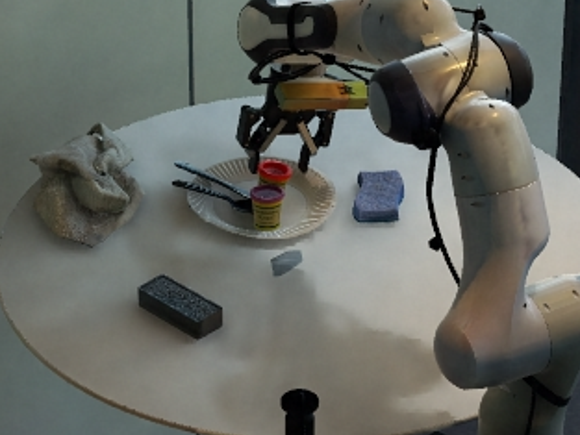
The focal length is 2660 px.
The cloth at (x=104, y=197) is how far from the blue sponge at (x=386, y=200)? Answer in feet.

The vector from the blue sponge at (x=386, y=200) to the cloth at (x=104, y=197) has a length of 1.4 ft.

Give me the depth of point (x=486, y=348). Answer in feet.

From where the picture was taken, point (x=486, y=348) is about 10.9 ft away.

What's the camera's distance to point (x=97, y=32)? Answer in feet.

Looking through the camera, point (x=97, y=32) is about 14.4 ft away.

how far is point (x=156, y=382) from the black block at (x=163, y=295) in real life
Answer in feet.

A string stretched from the black block at (x=163, y=295) to point (x=156, y=382) would measure 0.6 ft.

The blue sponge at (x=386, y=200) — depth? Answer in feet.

In this image, the depth of the blue sponge at (x=386, y=200) is roughly 13.0 ft.

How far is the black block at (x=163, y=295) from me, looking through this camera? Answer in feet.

The black block at (x=163, y=295) appears at a camera distance of 12.3 ft.

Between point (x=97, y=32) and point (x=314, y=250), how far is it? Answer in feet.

The straight-line distance between point (x=314, y=250) and point (x=97, y=32) is 2.3 ft.

